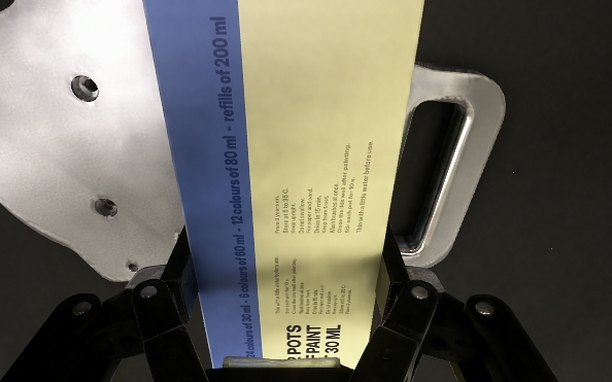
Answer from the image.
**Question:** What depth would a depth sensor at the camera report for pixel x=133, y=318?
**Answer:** 11.6 cm

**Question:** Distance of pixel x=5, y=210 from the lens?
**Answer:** 24.4 cm

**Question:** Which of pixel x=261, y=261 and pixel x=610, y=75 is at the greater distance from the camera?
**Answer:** pixel x=610, y=75

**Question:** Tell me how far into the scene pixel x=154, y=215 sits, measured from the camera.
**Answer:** 22.3 cm

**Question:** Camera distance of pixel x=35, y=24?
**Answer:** 17.0 cm

